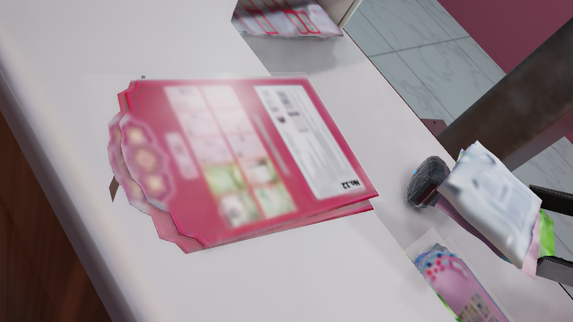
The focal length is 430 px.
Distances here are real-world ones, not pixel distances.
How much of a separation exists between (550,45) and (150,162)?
867 millimetres

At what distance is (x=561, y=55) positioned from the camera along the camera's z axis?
82.3 cm

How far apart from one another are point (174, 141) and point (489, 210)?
9.43 inches

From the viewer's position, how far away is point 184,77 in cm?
33.6

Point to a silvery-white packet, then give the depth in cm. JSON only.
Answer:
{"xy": [481, 179], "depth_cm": 34.7}

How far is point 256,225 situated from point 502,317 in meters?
0.41

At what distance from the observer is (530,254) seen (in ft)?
1.11

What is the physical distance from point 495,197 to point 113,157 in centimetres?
28.6

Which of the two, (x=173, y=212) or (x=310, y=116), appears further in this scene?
(x=310, y=116)

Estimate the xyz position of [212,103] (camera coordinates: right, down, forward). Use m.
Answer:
(-0.057, -0.044, 0.334)

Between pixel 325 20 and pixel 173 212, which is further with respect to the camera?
pixel 325 20

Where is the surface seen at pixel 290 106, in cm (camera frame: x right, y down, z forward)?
(0.3, -4.8, 37.4)

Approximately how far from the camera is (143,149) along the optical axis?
28.3 centimetres

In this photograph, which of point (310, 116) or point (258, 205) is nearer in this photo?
point (258, 205)

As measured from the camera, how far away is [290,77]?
39.8cm

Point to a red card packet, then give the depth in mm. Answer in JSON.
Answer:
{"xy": [185, 156], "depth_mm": 294}

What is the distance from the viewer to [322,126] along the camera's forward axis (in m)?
0.38

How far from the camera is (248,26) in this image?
0.67m

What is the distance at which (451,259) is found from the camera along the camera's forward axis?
54.9 centimetres
